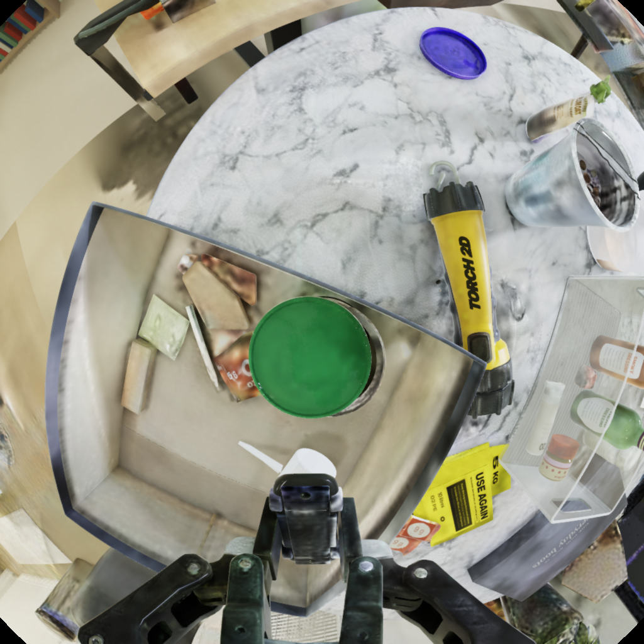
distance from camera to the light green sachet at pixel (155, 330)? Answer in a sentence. It's roughly 26 cm from the lens.
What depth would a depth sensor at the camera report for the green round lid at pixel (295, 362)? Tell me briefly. Roughly 21 cm.
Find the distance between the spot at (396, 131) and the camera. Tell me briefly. Approximately 25 cm.
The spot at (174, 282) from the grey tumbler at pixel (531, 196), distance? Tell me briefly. Just about 35 cm.
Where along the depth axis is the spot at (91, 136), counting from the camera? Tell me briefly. Depth: 86 cm.
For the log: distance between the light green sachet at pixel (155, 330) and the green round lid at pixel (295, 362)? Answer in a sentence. The distance is about 16 cm.
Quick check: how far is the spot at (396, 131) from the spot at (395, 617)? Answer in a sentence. I'd say 76 cm.
